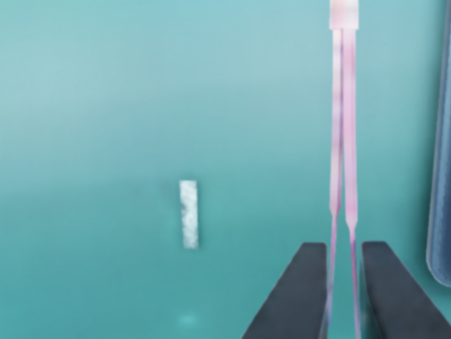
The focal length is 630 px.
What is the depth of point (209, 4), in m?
0.247
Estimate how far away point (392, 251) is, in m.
0.097
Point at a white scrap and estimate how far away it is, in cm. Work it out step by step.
Pixel: (189, 221)
Opposite edges: (187, 180), (190, 249)
Span in pixels = sqrt((190 - 187)**2 + (249 - 180)**2) = 69 px
True span ~ 2.7 cm
Distance from the camera = focal length * true span / span in pixels = 630 * 2.7 / 69 = 24.7 cm
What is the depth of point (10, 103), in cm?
24.9
